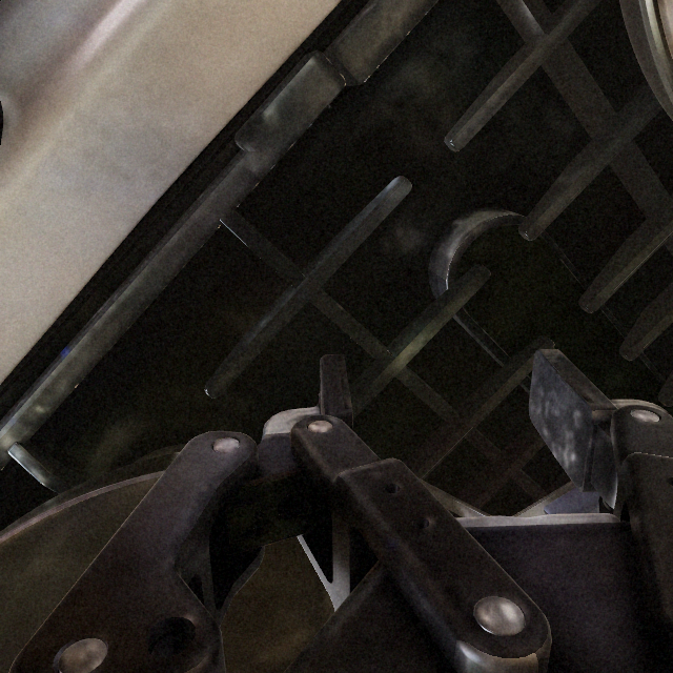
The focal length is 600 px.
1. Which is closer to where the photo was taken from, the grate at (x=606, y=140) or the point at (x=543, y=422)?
The point at (x=543, y=422).
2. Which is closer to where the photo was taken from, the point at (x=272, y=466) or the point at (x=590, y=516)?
The point at (x=590, y=516).
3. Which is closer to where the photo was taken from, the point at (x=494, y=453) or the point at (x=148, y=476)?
The point at (x=148, y=476).
